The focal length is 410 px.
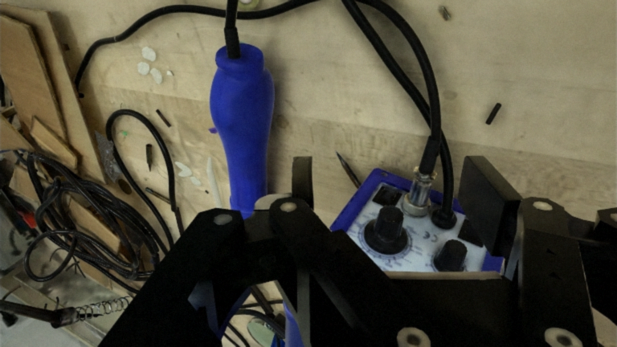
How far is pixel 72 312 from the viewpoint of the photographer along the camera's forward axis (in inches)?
24.30

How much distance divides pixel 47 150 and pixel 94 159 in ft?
0.209

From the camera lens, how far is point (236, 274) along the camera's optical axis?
117 millimetres

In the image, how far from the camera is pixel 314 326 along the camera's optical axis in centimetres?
10.3

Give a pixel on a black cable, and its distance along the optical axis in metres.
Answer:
(403, 76), 0.250 metres

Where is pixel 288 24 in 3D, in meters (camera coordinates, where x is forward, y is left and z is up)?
(0.282, 0.014, 0.103)

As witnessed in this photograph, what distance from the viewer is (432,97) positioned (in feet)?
0.750

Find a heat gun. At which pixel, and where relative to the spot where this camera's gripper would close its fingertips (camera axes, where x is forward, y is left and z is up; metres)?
(243,79), offset (0.104, 0.075, 0.063)

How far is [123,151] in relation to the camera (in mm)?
498

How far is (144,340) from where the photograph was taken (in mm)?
76

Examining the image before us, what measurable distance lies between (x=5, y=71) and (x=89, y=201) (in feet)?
0.540

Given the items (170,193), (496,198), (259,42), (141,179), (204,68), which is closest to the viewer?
(496,198)

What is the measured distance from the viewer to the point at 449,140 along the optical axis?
0.268 metres

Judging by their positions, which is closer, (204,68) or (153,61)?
(204,68)

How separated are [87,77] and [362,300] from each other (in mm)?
468

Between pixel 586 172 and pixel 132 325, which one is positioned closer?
pixel 132 325

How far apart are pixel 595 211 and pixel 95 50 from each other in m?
0.443

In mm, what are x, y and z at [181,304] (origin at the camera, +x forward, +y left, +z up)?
(84, 26, -27)

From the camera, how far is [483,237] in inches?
5.59
